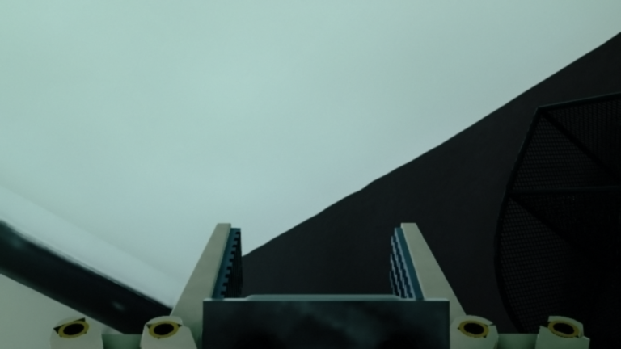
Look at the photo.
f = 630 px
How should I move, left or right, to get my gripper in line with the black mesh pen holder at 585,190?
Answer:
Right.
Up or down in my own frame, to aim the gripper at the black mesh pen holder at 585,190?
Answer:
Down.
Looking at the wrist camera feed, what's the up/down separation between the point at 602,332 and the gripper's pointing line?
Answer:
Down 0.135m.
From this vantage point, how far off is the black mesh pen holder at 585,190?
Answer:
0.323m.
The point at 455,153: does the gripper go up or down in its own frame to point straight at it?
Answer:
Down.
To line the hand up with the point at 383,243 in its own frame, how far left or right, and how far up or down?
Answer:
Right 0.071m and down 0.196m.
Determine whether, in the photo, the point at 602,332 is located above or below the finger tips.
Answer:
Below.
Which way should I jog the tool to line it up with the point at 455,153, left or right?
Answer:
Right.
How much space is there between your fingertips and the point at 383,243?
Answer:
0.446m.
